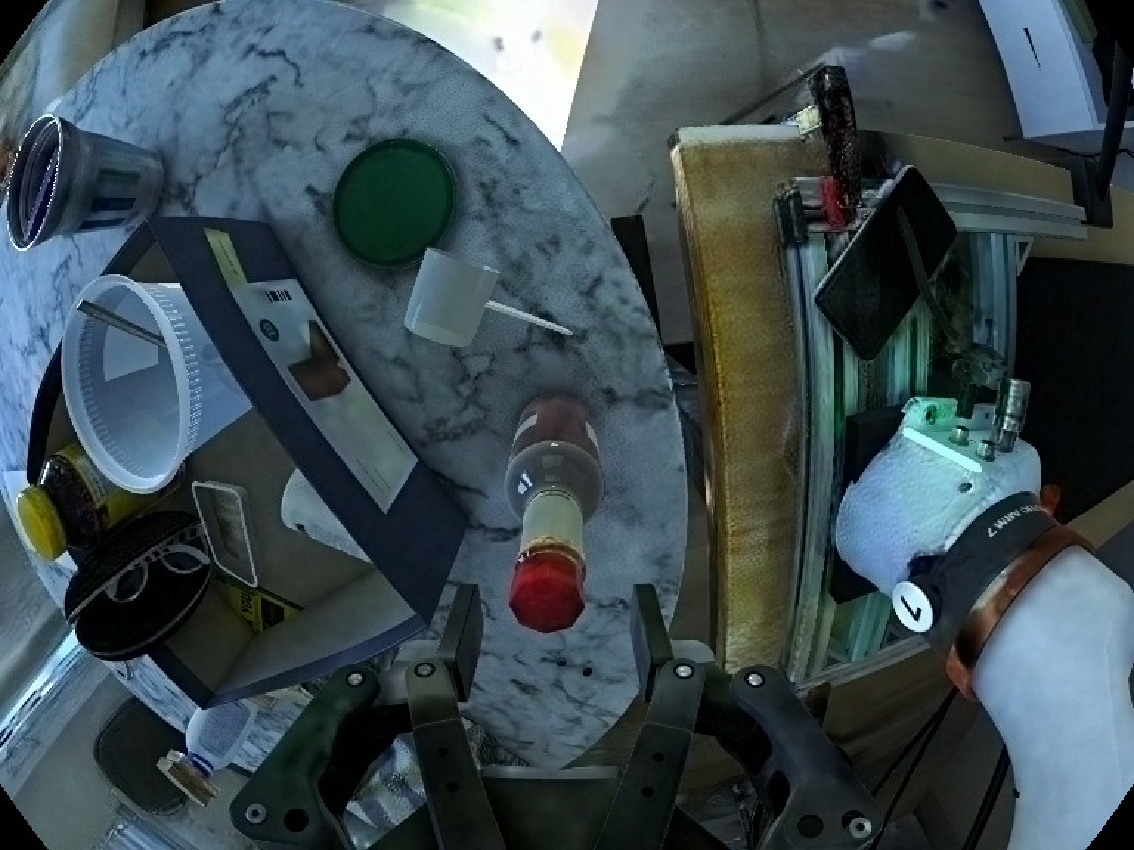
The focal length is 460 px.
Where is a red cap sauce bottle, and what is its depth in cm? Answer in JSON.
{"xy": [538, 474], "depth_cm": 20.7}
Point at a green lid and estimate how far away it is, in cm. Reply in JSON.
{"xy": [392, 229], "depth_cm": 26.0}
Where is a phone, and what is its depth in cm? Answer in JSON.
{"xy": [863, 276], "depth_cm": 26.1}
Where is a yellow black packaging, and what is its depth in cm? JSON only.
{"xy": [263, 619], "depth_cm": 37.1}
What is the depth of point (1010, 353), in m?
0.283
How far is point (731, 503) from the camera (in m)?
0.364
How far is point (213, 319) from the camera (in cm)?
17.5
